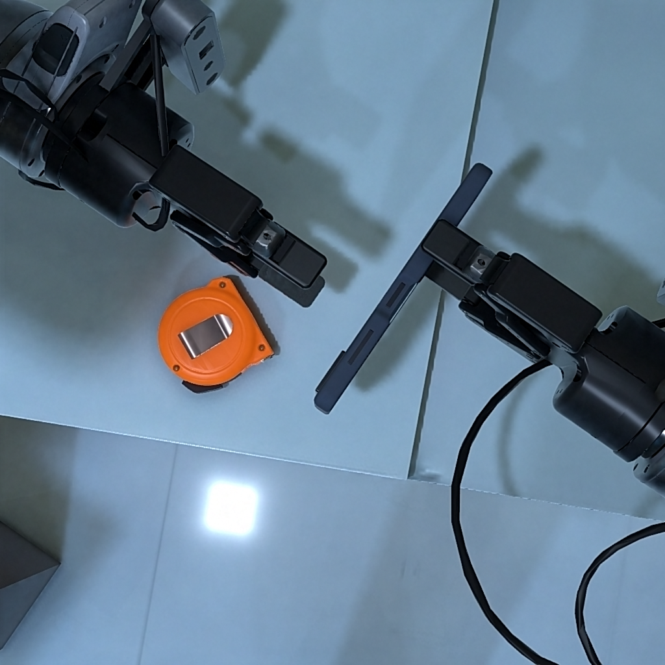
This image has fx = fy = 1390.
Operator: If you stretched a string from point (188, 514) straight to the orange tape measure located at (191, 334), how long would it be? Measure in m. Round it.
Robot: 0.9 meters
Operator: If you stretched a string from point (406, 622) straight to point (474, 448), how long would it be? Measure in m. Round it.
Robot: 0.9 meters
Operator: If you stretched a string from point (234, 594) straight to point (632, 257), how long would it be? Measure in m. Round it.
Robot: 1.0 meters
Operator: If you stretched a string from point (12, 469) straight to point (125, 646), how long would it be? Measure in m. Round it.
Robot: 0.3 meters
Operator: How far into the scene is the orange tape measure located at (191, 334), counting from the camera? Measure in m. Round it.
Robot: 0.9 meters
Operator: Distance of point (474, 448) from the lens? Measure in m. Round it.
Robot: 1.0 meters
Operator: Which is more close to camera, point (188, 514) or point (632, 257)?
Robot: Point (632, 257)
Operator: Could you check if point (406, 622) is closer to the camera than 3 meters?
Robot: Yes
